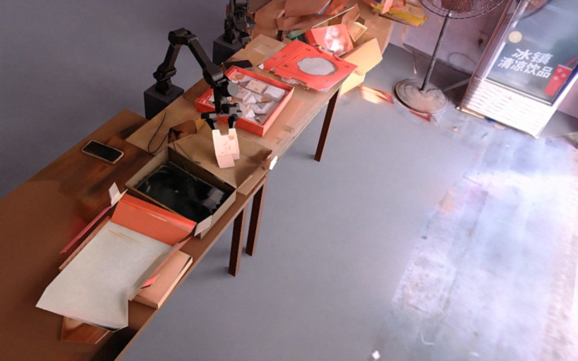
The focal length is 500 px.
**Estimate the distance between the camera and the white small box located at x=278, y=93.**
2.51 m

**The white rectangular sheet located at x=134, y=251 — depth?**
1.78 m

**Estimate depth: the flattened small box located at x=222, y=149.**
2.11 m

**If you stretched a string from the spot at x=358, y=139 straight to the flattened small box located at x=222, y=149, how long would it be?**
1.65 m

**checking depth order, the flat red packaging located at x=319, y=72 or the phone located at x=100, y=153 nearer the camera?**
the phone

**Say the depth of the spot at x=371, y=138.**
3.59 m

